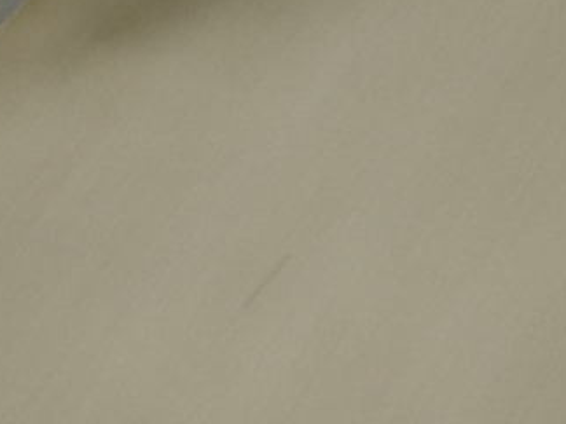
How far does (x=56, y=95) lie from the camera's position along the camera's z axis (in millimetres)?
1389

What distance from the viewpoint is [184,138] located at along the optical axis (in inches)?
54.23

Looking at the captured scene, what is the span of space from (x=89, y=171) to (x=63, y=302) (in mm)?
64

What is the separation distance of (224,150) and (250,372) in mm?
106

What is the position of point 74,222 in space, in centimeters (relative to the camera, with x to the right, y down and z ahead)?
(-6.8, 0.3, 134.2)

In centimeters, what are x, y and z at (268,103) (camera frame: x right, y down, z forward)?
(-0.5, -3.7, 139.4)

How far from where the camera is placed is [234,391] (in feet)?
4.229

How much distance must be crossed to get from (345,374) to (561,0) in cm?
21.1

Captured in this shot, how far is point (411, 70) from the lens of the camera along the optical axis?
4.635 ft

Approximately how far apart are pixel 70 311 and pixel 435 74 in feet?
0.579

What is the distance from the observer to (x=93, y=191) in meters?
1.354

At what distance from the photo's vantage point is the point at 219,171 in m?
1.366

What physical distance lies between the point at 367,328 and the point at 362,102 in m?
0.112

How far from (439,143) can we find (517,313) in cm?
8.5

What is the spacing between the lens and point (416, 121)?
54.84 inches

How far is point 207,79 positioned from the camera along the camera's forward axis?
1401 mm

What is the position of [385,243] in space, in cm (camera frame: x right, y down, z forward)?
(3.4, 1.0, 134.6)

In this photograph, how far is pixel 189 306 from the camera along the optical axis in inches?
51.83
